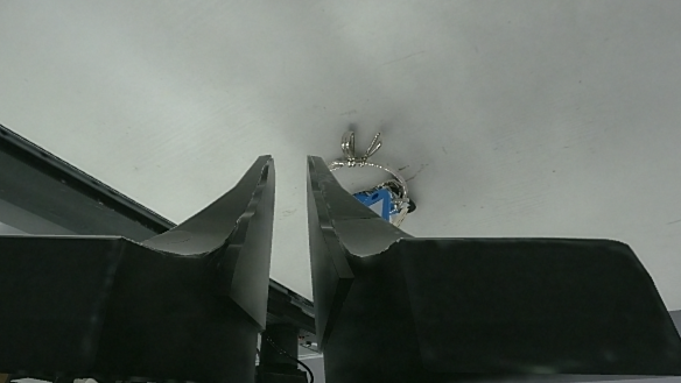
Which of the two, pixel <553, 338> or the silver keyring near <344, 142>, is further from the camera? Return JSON.

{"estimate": "silver keyring near <344, 142>"}

What's the camera-distance offset of pixel <40, 1> beyond pixel <160, 292> (mm)? Return JSON.

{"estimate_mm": 148}

Which of pixel <232, 108> and pixel <99, 191> is the camera farther from? Return JSON.

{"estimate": "pixel <99, 191>"}

How far from the camera would you say pixel <124, 163> is (mm)? Return JSON.

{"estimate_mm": 298}

Find the depth of pixel <5, 158>. [mm] Return JSON.

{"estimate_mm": 289}

Between the silver keyring near <344, 142> and pixel <553, 338>, what's the distance (mm)? Return JSON.

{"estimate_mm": 250}

